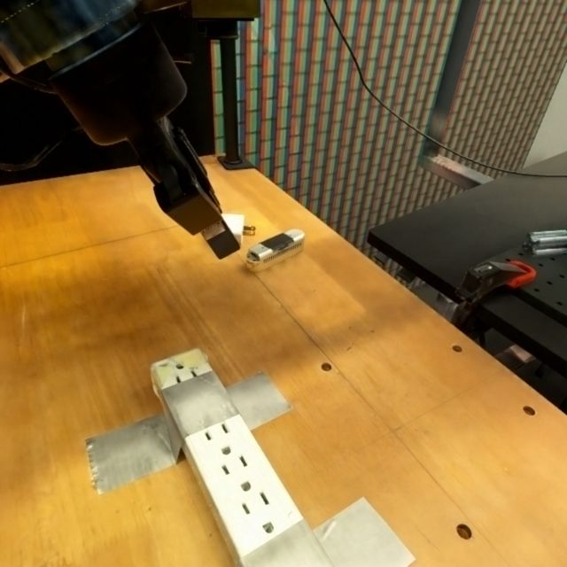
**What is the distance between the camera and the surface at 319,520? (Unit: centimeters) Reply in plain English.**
Measured from the camera, the surface at 319,520 is 28.2 cm away.

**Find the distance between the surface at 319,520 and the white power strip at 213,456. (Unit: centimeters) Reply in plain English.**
The surface at 319,520 and the white power strip at 213,456 sit about 8.1 cm from each other.

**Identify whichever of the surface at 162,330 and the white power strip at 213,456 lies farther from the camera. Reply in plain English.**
Ranking the surface at 162,330 and the white power strip at 213,456 by depth, the farther comes out as the surface at 162,330.

